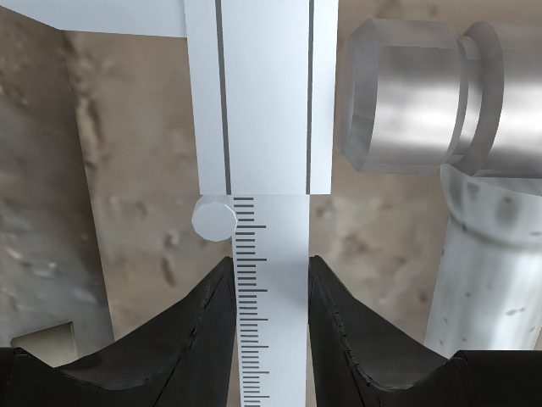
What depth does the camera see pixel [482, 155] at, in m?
Close to 0.12 m.
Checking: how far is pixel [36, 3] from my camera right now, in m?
Looks like 0.11 m.
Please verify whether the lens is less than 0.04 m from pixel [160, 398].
No
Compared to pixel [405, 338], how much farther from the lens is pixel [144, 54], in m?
0.05 m.
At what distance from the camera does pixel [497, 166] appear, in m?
Close to 0.12 m.
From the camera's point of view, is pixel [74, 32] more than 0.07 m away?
Yes
